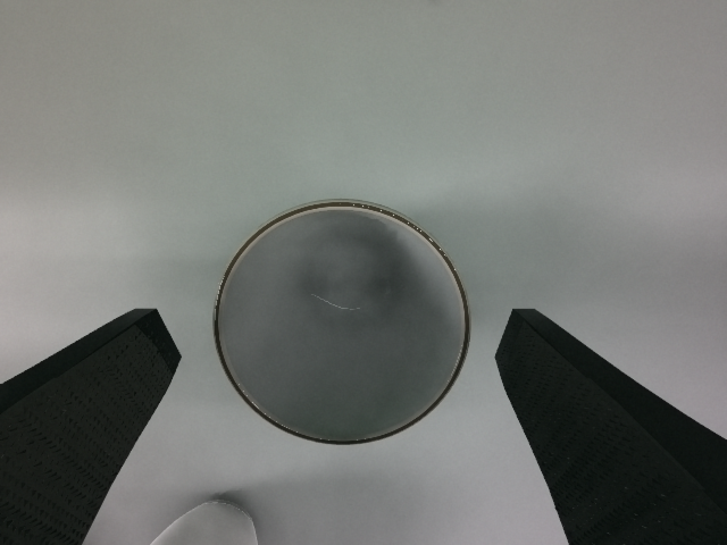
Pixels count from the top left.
Looking through the camera, pixel (180, 395) is about 0.167 m away.
Looking through the camera, the light blue cup @ (307, 311) is about 0.142 m away.
Looking through the camera, pixel (325, 513) is about 0.181 m away.
Looking through the camera, pixel (211, 92) is about 0.139 m away.
Looking through the camera, pixel (558, 449) is about 0.064 m away.
Looking through the camera, pixel (230, 106) is about 0.140 m away.
Pixel (284, 157) lies at roughly 0.144 m from the camera.
Looking through the camera, pixel (460, 244) is about 0.152 m away.
